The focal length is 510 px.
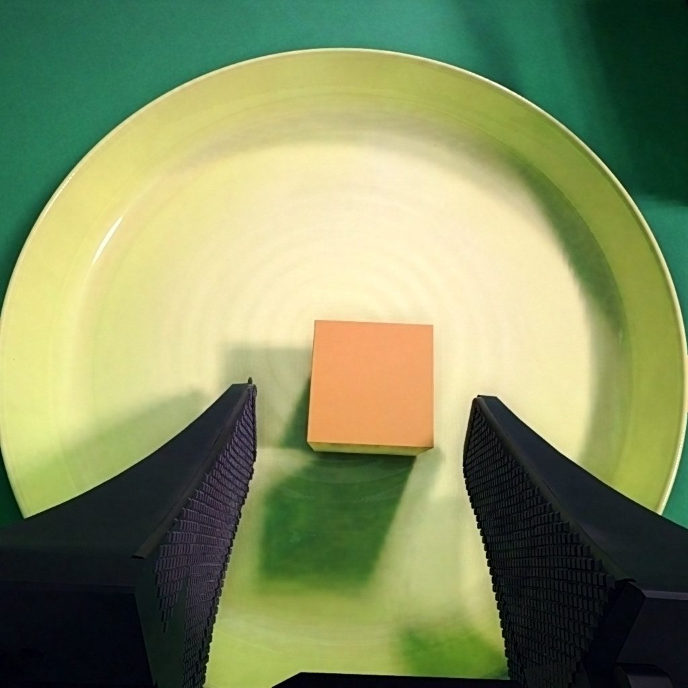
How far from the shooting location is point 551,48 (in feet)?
0.620

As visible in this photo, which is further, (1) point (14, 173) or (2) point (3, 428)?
(1) point (14, 173)

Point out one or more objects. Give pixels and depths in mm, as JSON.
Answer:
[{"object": "orange cube block", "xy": [358, 395], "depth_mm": 120}]

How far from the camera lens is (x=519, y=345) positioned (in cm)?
15.4

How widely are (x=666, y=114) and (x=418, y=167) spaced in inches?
3.64

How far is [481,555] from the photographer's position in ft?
0.452

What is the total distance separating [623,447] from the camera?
140 mm

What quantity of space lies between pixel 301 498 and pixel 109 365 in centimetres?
7.0

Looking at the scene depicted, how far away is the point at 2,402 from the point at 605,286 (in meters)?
0.174

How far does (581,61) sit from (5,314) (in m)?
0.210

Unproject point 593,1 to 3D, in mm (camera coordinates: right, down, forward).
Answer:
(96, -132, 195)

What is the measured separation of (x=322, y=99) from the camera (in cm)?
17.3

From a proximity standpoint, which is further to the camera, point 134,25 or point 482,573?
point 134,25

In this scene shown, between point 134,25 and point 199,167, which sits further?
point 134,25

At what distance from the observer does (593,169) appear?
151 mm

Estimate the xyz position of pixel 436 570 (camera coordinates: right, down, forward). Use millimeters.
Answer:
(25, 61, 137)

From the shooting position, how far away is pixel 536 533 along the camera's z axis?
84 mm

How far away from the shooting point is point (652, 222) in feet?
0.548
